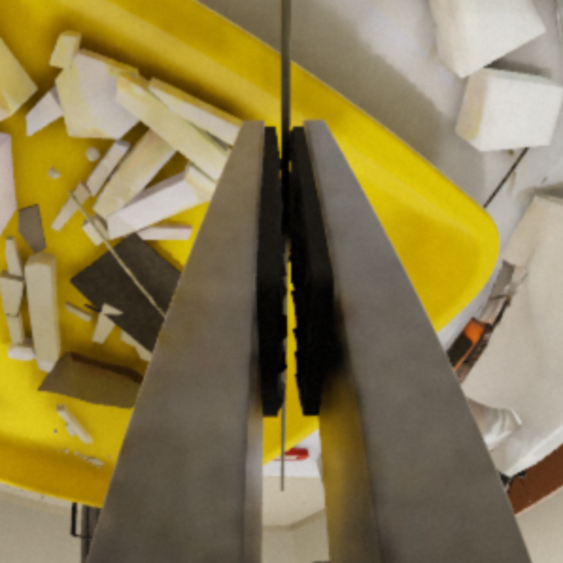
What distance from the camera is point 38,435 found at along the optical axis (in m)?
0.267

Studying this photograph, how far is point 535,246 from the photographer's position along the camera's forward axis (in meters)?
0.203

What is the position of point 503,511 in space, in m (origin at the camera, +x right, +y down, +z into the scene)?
(0.012, 0.014, 0.019)

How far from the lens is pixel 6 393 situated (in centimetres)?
22.5

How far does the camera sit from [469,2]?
102mm

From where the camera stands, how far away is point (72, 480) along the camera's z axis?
284 millimetres

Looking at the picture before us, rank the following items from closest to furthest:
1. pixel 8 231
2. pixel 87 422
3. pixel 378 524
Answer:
pixel 378 524
pixel 8 231
pixel 87 422

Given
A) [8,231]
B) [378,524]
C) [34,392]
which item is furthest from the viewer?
[34,392]

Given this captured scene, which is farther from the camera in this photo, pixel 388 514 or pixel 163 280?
pixel 163 280

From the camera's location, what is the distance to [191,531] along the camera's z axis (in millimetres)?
19

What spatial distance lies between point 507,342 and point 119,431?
0.889ft

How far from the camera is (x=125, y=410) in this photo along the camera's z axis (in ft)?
0.821

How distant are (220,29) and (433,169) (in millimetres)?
77

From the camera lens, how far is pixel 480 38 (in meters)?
0.110

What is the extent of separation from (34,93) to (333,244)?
0.419ft

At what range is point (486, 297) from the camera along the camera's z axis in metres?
0.240

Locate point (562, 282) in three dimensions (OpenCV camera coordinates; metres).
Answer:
(0.161, 0.008, 0.198)

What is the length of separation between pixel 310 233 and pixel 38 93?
123 mm

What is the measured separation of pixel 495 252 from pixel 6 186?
0.192 meters

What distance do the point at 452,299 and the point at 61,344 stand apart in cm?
19.6

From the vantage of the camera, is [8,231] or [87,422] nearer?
[8,231]

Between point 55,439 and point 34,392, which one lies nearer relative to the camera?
point 34,392

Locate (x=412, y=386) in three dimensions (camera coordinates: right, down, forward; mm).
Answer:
(9, 7, 26)
